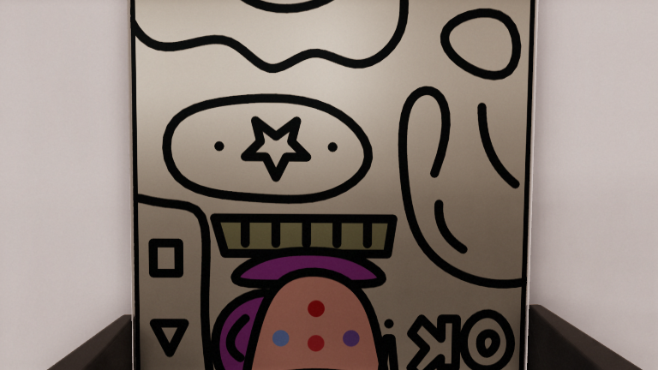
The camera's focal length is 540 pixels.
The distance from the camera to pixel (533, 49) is 4.2 inches.
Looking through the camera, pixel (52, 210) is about 4.8 inches away.
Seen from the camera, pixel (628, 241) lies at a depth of 4.8 inches.
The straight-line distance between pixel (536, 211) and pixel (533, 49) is 1.5 inches.
